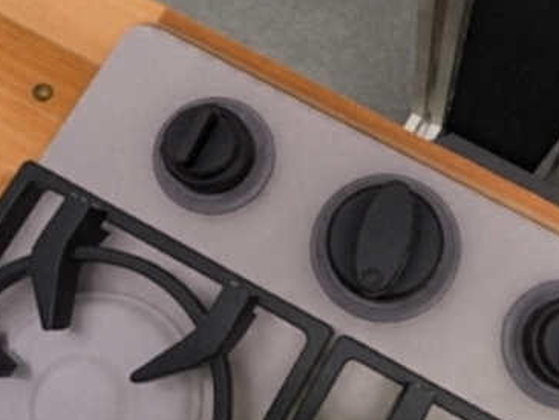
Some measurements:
which of the knob at pixel (195, 141) and the surface at (112, 65) does the camera see from farther away
the surface at (112, 65)
distance the surface at (264, 200) and the knob at pixel (195, 141)
[m] A rough figure will do.
0.04 metres
how much further is the surface at (294, 52) than the surface at (28, 287) from the cam
[m] A rough figure will do.
0.69 metres
In terms of depth, which comes first from the camera: the surface at (394, 74) or the surface at (264, 200)?
the surface at (264, 200)
From where this photo was taken, how far away is the surface at (225, 272) (m)? A rough figure will do.
0.20 metres
The surface at (386, 14) — depth (m)? A rough figure will do.
0.90 metres
